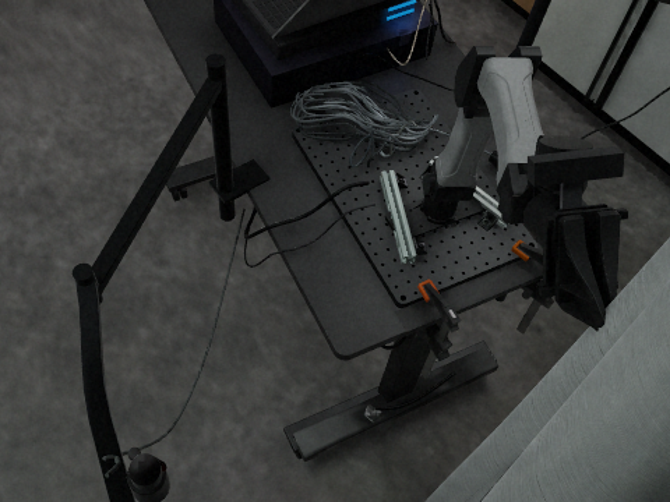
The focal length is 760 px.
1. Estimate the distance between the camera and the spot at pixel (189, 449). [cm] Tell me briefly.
Its depth is about 199 centimetres.
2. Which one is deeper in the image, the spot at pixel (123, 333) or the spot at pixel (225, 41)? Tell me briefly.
I'd go with the spot at pixel (123, 333).
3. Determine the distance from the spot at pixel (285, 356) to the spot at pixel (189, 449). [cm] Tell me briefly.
Straight line: 37 centimetres.
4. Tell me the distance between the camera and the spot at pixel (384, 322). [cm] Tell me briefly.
Approximately 133 centimetres.
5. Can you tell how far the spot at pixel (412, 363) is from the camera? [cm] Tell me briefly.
The spot at pixel (412, 363) sits about 181 centimetres away.
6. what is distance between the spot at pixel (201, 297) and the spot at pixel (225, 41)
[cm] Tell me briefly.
My estimate is 84 centimetres.
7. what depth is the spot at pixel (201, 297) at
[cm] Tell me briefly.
Roughly 225 centimetres from the viewpoint.
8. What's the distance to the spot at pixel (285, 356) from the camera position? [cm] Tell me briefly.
Approximately 216 centimetres.
